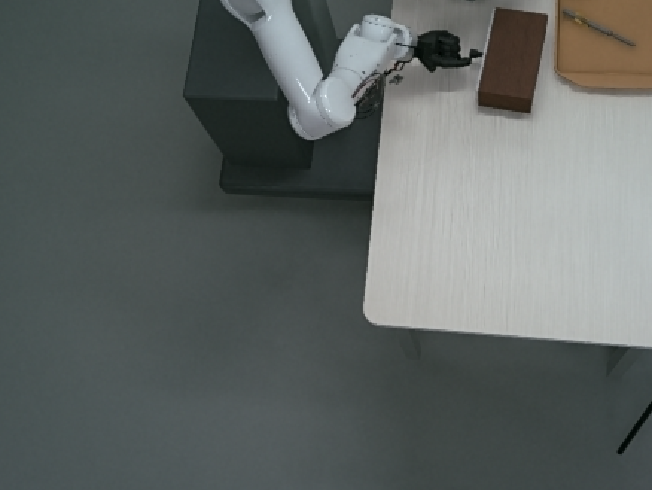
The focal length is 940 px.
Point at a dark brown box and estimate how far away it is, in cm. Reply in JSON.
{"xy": [520, 54], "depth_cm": 218.6}
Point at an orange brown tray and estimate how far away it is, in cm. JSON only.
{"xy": [637, 5], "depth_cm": 226.4}
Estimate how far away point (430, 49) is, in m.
2.140
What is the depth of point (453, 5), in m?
2.353
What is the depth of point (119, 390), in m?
2.906
